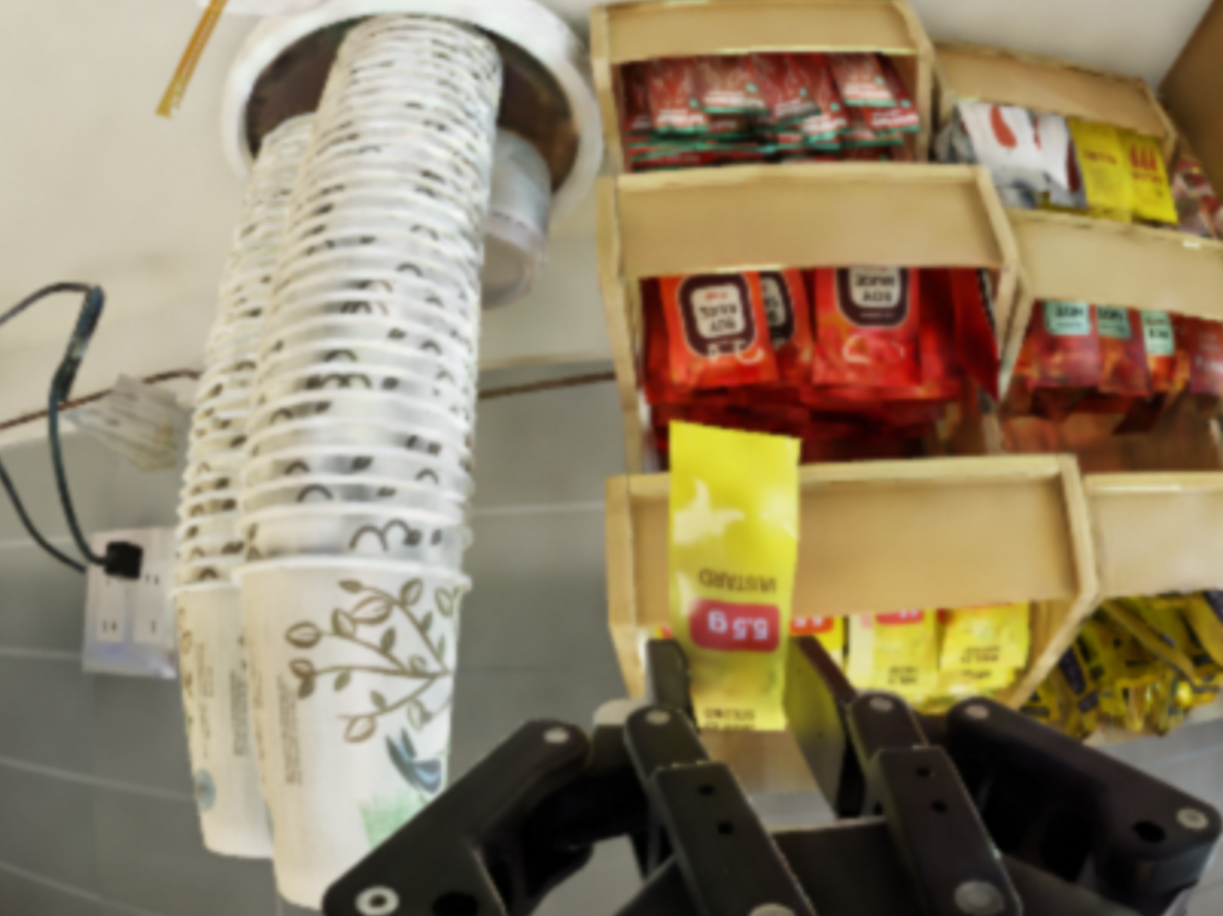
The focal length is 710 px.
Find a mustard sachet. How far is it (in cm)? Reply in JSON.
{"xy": [731, 494], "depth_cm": 15.7}
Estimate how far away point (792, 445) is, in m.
0.157
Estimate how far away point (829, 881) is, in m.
0.082
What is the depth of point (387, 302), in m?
0.231
